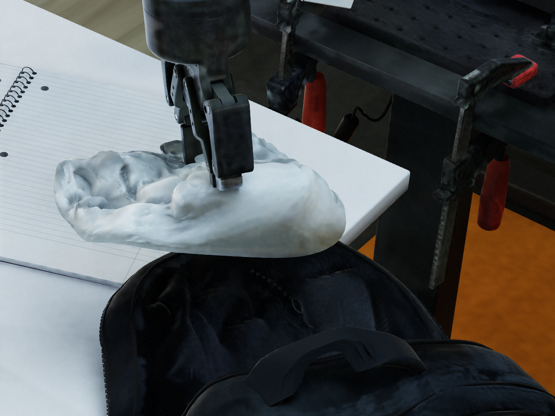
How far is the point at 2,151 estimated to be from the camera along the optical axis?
6.007 ft

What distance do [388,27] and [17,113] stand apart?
35.9 cm

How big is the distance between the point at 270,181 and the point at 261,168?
1.3cm

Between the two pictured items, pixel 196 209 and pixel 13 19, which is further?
pixel 13 19

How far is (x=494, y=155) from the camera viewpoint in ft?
6.372

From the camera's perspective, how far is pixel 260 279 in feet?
5.438

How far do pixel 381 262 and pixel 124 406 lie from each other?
0.649 metres

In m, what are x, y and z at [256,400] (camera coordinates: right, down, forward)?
(-0.014, 0.127, 1.371)

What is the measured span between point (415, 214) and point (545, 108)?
245 millimetres

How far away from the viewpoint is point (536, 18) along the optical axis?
6.546 ft

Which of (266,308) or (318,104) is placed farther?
(318,104)

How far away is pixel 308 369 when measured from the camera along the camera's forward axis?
54.95 inches

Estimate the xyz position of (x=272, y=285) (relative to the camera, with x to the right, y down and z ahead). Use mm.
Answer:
(-4, 62, 1658)

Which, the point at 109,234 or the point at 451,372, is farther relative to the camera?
the point at 109,234

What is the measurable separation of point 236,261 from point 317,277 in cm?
6.8

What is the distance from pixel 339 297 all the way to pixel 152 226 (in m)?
0.231

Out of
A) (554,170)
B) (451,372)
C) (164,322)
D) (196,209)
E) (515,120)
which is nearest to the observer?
(451,372)

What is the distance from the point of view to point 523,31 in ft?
6.482

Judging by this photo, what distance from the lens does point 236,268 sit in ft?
5.436

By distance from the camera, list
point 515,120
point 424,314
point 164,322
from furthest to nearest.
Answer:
1. point 515,120
2. point 424,314
3. point 164,322

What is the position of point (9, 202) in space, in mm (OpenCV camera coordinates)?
(-228, -5, 1775)

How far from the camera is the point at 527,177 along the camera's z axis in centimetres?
302.9

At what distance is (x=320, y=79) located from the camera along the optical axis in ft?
6.750
